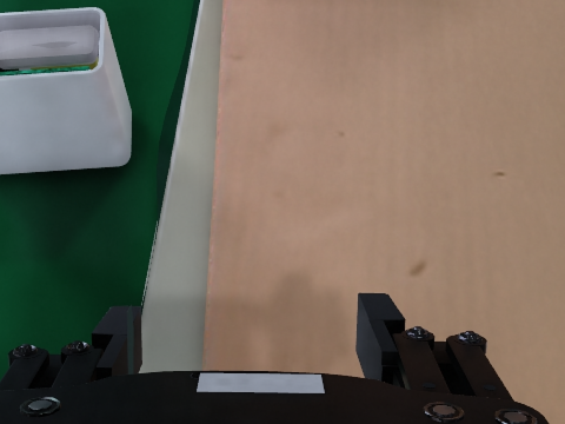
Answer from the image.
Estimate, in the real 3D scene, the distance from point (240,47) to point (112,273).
roughly 0.109 meters

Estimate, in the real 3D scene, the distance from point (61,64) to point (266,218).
roughly 0.089 meters

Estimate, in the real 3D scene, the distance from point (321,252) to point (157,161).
roughly 0.077 meters

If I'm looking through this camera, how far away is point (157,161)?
roughly 0.293 meters

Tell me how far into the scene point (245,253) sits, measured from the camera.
roughly 0.263 meters

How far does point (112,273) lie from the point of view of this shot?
roughly 0.269 meters

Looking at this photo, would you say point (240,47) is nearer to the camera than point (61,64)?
no

